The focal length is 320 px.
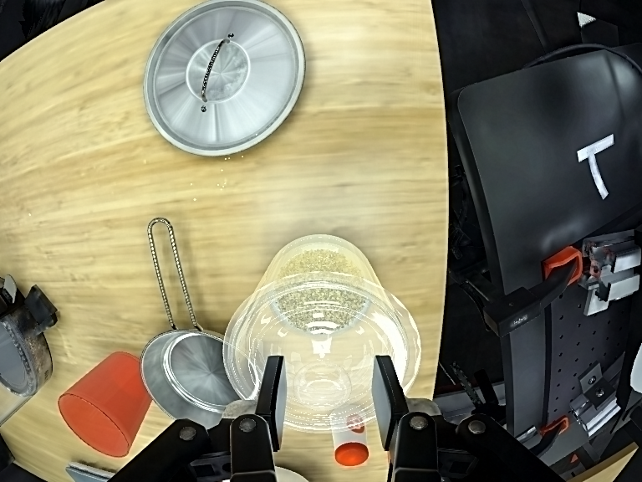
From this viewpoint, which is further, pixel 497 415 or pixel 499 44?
pixel 499 44

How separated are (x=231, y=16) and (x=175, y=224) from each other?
0.161m

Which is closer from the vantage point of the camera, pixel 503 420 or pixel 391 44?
pixel 391 44

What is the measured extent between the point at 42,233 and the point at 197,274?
180 millimetres

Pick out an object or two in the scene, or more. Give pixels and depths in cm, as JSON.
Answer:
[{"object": "silver pan lid", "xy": [196, 100], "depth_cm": 19.1}, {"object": "orange-red cup", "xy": [109, 412], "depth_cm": 18.1}]

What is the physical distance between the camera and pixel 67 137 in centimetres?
20.3

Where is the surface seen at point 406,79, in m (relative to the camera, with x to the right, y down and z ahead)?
(0.060, -0.112, 0.196)

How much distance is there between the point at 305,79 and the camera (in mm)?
196

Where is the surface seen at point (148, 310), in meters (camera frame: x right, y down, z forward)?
(-0.150, 0.060, 0.241)

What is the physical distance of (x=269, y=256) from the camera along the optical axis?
228 mm

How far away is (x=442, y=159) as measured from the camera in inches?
8.25

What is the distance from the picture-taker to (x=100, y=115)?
19.9 cm

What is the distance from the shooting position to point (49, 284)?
238 millimetres

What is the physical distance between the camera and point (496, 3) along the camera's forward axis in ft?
2.538

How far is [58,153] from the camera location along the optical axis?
20.6 centimetres

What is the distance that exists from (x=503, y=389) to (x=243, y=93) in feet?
4.733

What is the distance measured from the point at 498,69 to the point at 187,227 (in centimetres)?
109.5

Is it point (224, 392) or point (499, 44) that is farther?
point (499, 44)
